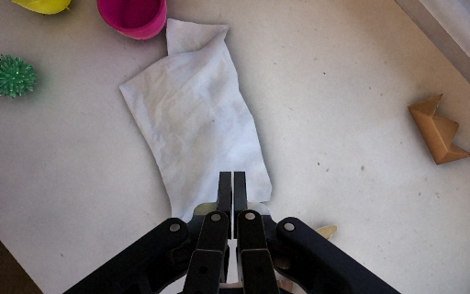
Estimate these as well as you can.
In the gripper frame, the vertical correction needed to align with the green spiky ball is two inches up.
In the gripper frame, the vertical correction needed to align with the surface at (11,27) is three inches up.
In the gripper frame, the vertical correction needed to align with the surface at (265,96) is one inch up.
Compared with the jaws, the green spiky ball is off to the left.
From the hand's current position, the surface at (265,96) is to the right.
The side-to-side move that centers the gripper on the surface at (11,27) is nine inches to the left.
